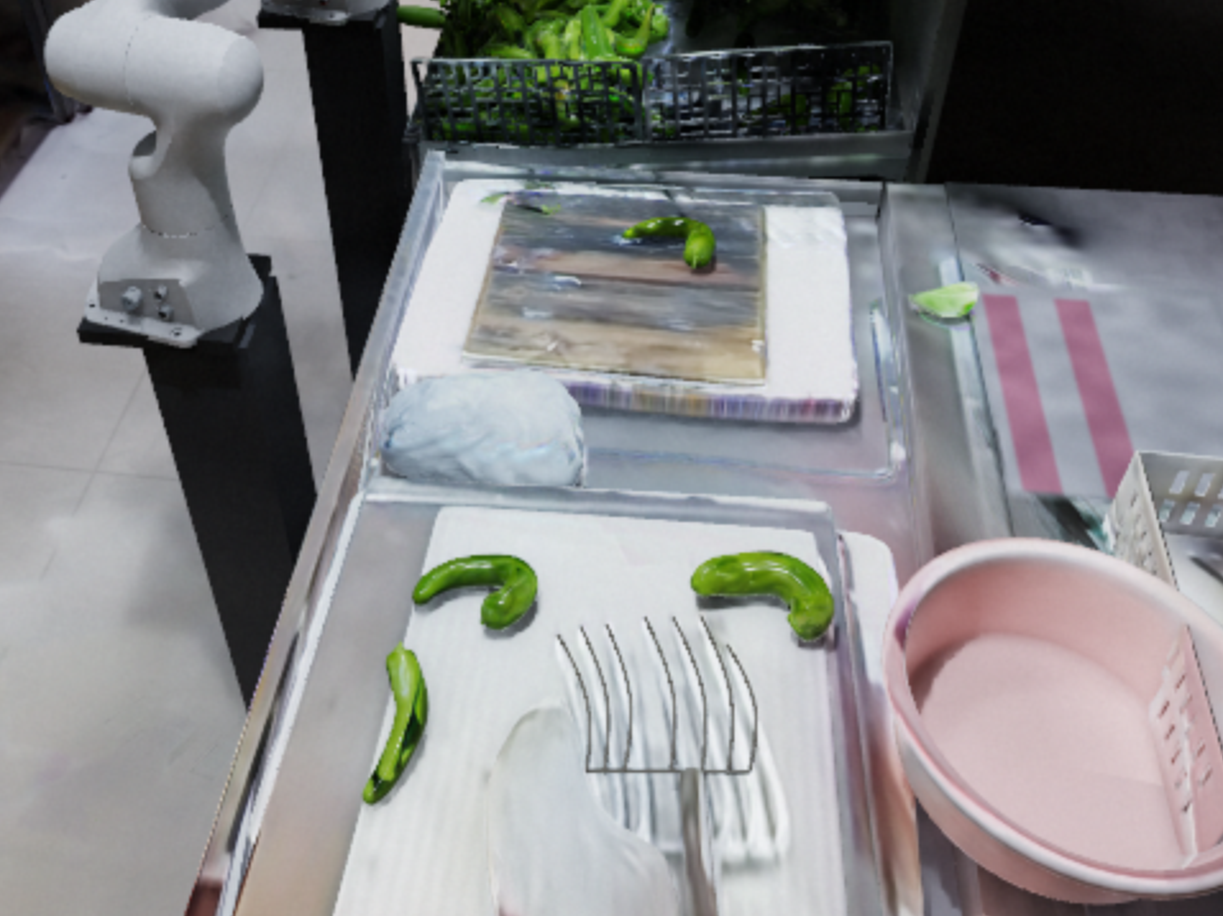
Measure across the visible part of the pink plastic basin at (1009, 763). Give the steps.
True size ≈ 32.2 cm
Edge pixels: (1063, 542), (1063, 900)
Size in pixels = 900 − 542 = 358 px
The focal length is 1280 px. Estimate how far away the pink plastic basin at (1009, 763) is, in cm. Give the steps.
Distance from the camera = focal length × true size / size in pixels = 1280 × 32.2 / 358 = 115.1 cm
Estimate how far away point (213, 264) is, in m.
1.533
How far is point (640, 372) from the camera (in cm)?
165.3
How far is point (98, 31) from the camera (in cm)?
137.3
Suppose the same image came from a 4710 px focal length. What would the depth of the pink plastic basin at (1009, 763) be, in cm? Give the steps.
Distance from the camera = focal length × true size / size in pixels = 4710 × 32.2 / 358 = 423.6 cm
